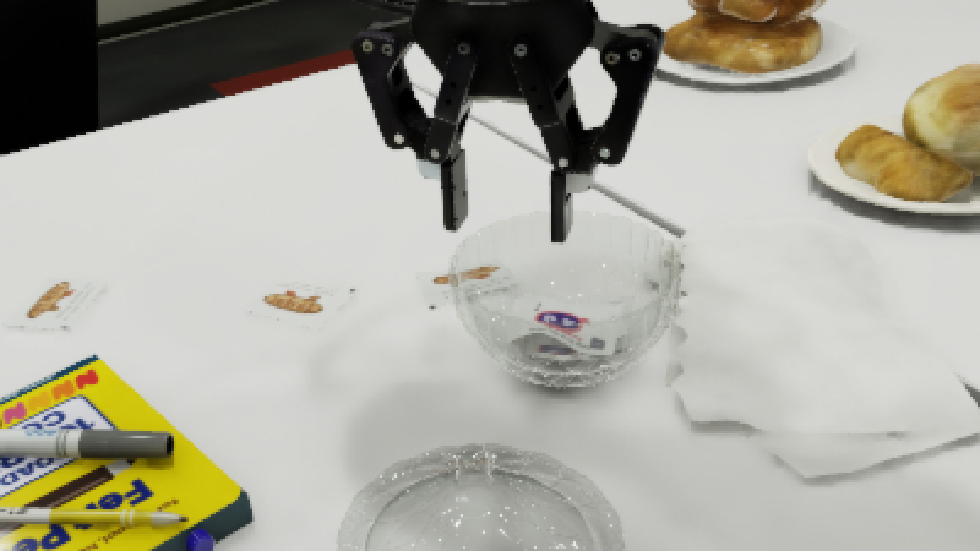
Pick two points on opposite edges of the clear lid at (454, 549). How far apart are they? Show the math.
Real span ≈ 12.4 cm
Edges: (338, 549), (624, 549)
Span in pixels = 624 - 338 = 286 px
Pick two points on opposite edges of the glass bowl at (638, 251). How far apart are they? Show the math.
Real span ≈ 11.5 cm
Edges: (453, 299), (678, 299)
Span in pixels = 678 - 453 = 225 px
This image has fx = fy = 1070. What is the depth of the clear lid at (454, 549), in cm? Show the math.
Depth = focal length · real span / span in pixels = 1070 · 12.4 / 286 = 46.4 cm
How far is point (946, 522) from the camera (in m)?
0.47
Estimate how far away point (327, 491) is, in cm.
53.0
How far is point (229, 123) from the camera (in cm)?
98.0
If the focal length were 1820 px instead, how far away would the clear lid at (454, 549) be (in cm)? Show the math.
Depth = focal length · real span / span in pixels = 1820 · 12.4 / 286 = 78.9 cm
